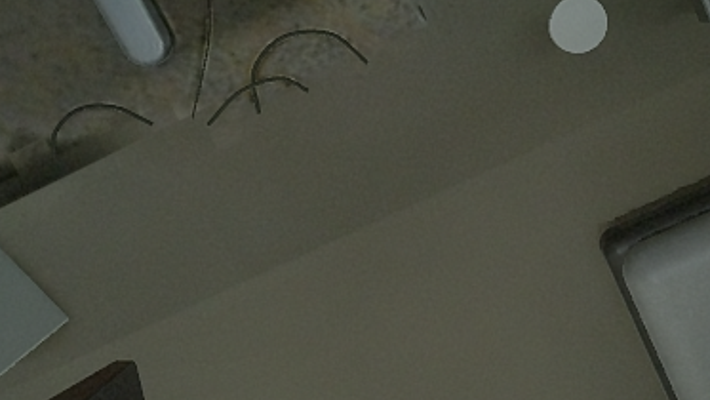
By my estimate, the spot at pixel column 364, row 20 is 1037 mm from the camera.
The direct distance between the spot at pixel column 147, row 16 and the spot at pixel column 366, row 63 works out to 305 mm.
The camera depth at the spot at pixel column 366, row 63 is 1045 mm.
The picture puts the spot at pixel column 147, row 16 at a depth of 1037 mm.
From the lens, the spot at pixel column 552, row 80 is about 1028 mm away.
